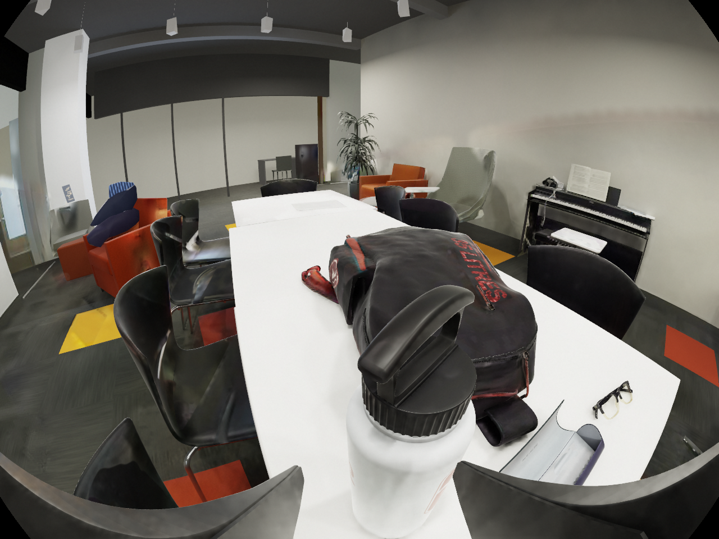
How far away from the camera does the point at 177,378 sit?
73.6cm

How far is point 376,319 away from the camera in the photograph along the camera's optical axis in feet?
1.221

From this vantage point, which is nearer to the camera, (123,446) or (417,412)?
(417,412)

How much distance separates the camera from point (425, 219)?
1.554 meters

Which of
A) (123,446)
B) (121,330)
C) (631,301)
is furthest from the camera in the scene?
(631,301)

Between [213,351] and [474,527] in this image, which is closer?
[474,527]

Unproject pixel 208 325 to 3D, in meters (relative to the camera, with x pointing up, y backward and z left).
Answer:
(-0.376, -1.768, 1.018)

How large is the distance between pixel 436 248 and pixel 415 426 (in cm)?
49.0

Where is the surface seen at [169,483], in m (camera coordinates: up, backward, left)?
(-0.839, -0.758, 0.742)

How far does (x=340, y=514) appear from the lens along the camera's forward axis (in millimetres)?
253

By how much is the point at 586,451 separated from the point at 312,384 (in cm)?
45.0

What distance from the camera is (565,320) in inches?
23.07

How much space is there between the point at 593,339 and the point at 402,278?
0.492m

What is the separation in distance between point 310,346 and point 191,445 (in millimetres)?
425

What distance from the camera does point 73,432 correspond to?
796 mm

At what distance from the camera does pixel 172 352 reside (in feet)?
2.592

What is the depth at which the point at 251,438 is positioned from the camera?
0.612m
